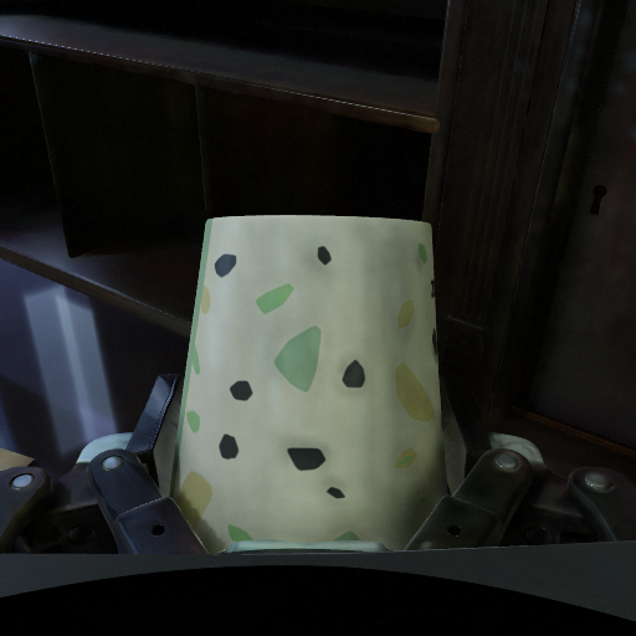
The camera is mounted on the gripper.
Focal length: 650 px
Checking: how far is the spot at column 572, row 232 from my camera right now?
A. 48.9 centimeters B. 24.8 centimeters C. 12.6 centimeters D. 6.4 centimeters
B
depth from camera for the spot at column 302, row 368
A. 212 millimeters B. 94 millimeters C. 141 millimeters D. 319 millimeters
C
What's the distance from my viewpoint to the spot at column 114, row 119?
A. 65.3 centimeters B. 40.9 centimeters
B
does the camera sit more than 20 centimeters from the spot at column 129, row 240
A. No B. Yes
B
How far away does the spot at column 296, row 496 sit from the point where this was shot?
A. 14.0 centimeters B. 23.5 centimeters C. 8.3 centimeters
A
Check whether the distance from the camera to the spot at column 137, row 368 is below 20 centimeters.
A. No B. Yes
A
